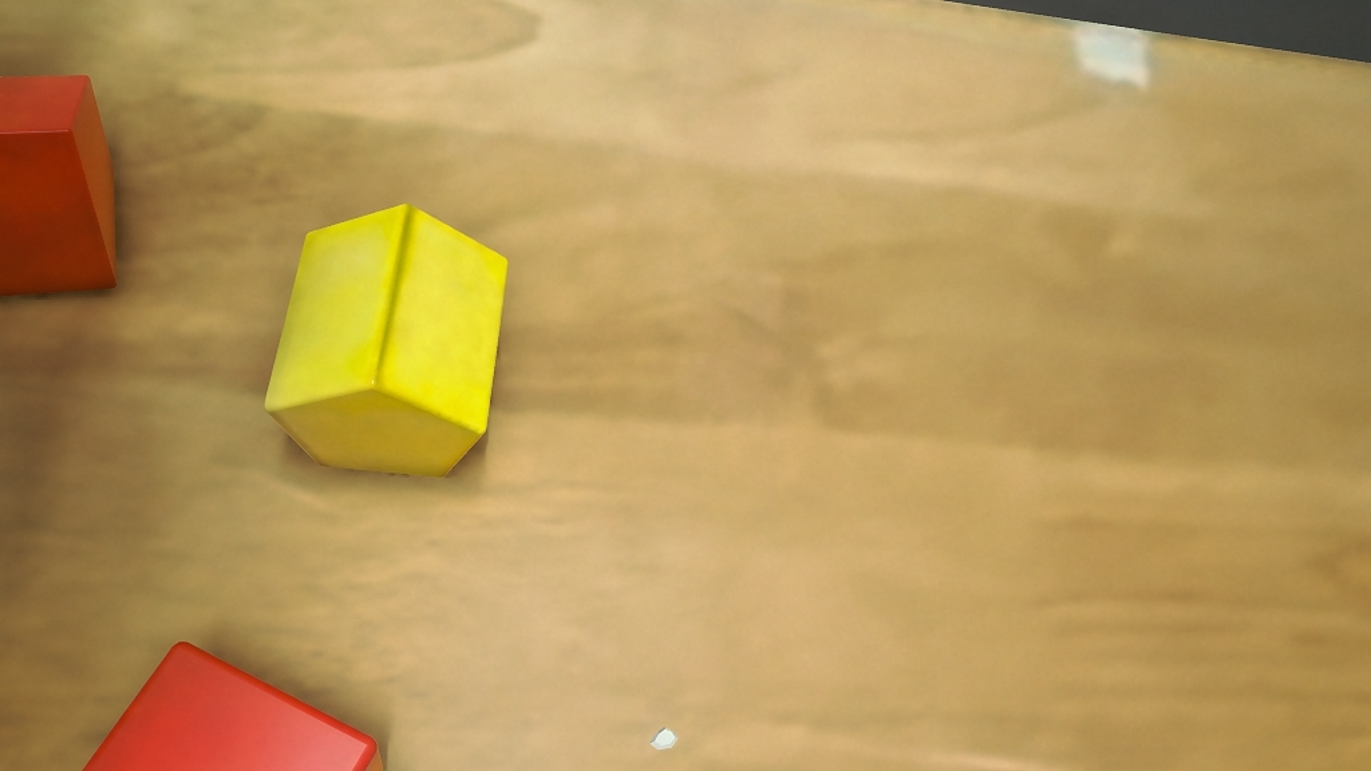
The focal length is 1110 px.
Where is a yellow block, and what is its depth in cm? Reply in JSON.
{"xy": [413, 307], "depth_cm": 20.5}
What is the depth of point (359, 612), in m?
0.212
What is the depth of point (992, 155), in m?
0.307
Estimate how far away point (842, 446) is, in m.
0.251
